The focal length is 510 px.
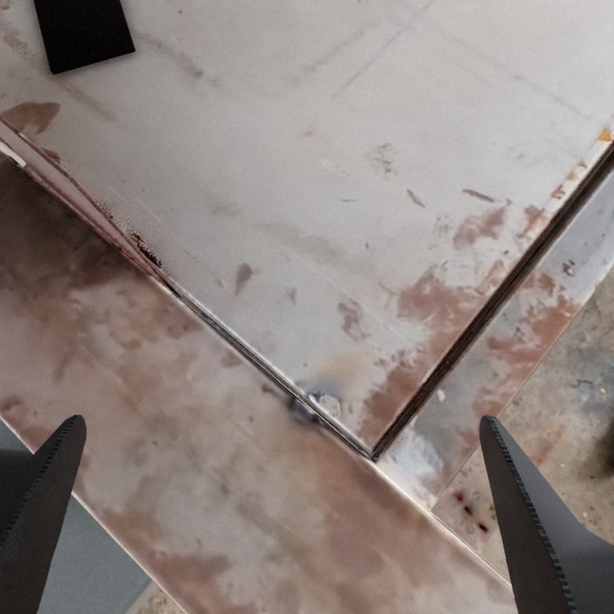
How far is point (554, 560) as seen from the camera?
8.1 centimetres

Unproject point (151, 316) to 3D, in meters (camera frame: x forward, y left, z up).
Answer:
(0.264, 0.080, -0.005)

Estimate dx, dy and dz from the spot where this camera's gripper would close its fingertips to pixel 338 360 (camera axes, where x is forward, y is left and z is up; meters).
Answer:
(0.138, -0.021, -0.005)

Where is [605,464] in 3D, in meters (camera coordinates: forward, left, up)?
(1.158, -0.675, -0.355)

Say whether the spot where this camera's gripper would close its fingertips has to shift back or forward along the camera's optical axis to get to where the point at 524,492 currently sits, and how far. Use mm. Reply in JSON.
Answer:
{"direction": "back", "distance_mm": 26}

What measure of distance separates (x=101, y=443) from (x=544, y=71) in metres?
0.32

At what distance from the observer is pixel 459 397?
0.25 meters

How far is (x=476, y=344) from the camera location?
0.26 metres

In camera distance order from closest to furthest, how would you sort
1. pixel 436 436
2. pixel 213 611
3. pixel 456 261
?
pixel 213 611
pixel 436 436
pixel 456 261

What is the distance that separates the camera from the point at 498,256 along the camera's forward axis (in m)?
0.27

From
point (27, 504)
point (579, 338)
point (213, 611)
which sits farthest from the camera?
point (579, 338)

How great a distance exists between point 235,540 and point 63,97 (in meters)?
0.27

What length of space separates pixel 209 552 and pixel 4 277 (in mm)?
177

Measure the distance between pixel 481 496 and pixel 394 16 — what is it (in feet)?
3.53

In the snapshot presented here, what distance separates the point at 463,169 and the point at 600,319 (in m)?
1.16

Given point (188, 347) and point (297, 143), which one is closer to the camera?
point (188, 347)

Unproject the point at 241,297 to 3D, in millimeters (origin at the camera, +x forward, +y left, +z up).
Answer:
(266, 34, 5)

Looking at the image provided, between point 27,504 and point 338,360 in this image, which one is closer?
point 27,504

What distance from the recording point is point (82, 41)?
1.025 feet

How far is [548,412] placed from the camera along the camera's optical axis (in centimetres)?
119.4

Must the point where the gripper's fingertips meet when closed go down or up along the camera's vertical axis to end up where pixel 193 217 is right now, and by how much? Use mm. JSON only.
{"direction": "up", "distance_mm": 70}

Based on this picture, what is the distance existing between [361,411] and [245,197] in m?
0.13

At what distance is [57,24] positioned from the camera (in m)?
0.32

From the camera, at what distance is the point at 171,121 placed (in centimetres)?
29.8

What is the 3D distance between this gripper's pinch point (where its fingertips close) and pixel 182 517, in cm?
14.8

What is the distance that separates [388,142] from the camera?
0.29 meters
